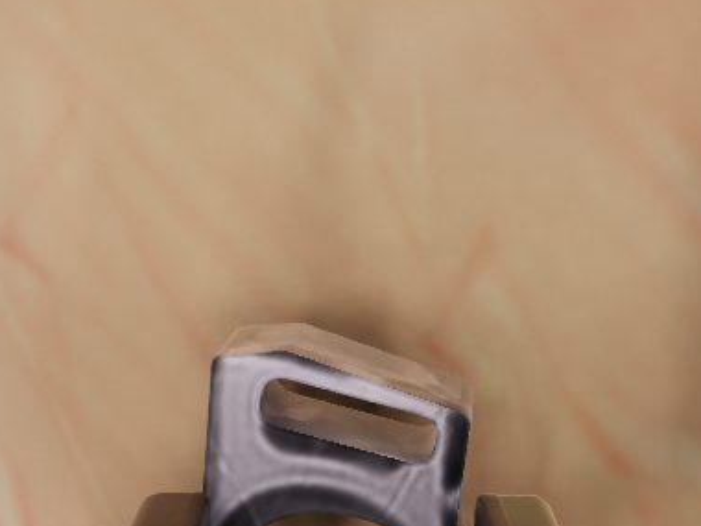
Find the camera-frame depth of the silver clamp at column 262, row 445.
5.2 inches

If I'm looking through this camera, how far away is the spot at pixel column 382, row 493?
5.2 inches

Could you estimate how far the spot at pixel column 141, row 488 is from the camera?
6.3 inches

